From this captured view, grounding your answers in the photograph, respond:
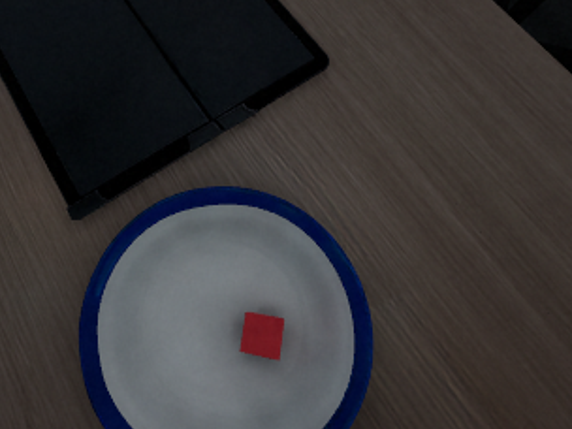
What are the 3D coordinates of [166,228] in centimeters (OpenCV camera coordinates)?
(-7.0, 0.9, 14.8)

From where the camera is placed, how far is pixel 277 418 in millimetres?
143

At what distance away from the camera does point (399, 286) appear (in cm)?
19.4

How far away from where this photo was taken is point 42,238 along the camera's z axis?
0.499 feet

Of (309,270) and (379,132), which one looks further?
(379,132)

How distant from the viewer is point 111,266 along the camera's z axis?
0.130m

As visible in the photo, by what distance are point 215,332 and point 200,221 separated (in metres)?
0.067

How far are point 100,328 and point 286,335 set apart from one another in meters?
0.102

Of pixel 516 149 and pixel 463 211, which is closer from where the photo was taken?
pixel 463 211

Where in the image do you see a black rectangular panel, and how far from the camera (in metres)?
(136, 81), 0.192 metres

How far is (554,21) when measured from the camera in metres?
1.419

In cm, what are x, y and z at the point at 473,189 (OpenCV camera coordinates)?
(11.2, -1.4, 22.4)

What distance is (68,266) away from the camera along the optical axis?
15.1cm

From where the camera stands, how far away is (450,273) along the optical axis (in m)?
0.203

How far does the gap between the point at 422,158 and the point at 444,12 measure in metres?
0.126

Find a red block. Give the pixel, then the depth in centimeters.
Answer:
(266, 339), 14.3 centimeters

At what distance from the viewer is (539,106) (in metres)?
0.253

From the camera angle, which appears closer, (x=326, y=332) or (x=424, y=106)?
(x=326, y=332)

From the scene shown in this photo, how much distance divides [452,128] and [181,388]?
24.3 centimetres
